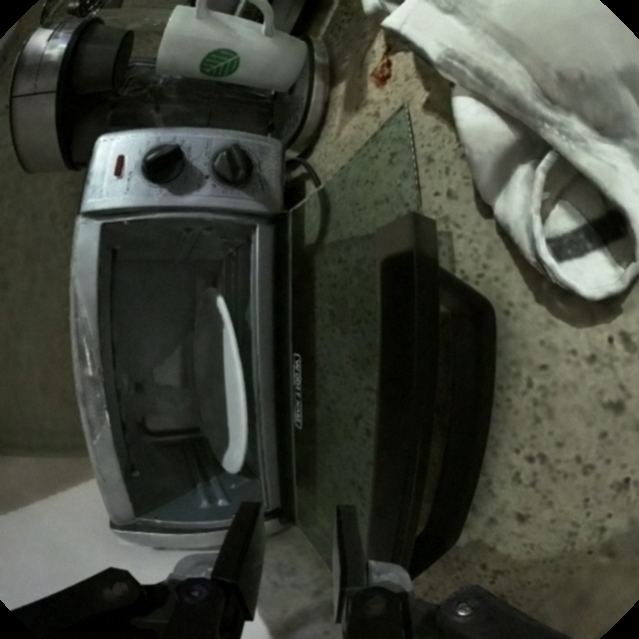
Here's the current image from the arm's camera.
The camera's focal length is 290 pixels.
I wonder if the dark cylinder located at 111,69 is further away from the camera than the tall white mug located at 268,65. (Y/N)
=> N.
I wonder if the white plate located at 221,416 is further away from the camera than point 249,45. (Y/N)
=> Y.
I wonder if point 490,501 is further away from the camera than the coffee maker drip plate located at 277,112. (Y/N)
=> N.
